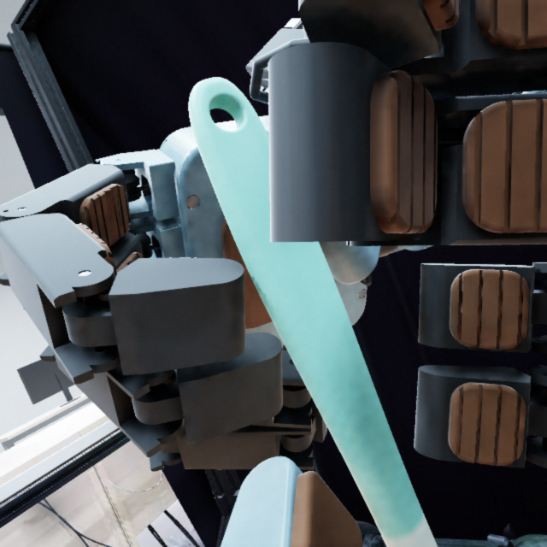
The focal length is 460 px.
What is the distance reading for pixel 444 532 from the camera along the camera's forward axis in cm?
129.6

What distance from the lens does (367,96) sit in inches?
1.87

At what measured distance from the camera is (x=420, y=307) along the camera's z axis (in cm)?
11.3

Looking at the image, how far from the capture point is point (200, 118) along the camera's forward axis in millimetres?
94

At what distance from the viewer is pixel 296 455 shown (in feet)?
0.540

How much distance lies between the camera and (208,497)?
1546 mm

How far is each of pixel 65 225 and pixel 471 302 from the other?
0.098 meters

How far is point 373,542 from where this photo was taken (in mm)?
1452

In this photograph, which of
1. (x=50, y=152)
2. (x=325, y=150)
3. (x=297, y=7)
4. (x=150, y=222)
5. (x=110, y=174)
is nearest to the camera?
(x=325, y=150)

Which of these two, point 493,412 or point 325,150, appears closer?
point 325,150

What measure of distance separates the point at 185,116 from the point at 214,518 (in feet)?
4.341

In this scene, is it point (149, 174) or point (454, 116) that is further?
point (149, 174)

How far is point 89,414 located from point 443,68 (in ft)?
6.595

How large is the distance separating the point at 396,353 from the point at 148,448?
129.9 centimetres

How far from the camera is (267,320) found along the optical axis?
207 mm

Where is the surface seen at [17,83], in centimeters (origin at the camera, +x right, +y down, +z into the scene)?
(-82.8, -61.5, 149.9)

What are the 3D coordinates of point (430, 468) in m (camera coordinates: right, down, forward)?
(0.440, 0.548, 1.301)

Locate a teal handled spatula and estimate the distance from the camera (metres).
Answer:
(325,321), 0.096 metres
